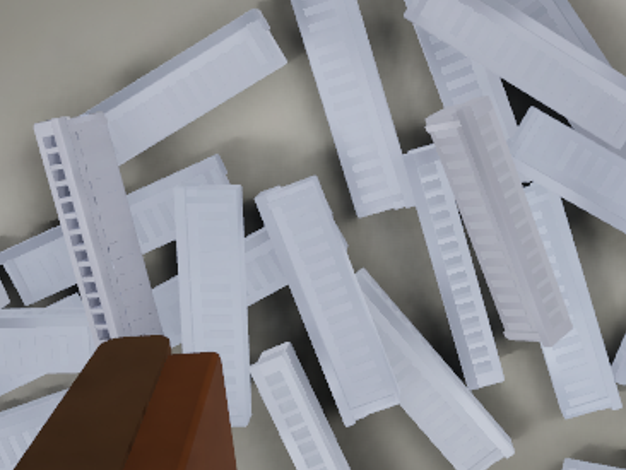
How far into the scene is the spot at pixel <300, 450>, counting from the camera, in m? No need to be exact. about 0.14 m
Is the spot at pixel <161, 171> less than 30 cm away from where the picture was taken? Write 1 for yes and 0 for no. 1
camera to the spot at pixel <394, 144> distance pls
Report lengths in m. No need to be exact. about 0.13 m
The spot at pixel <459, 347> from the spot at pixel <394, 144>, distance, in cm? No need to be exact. about 3 cm
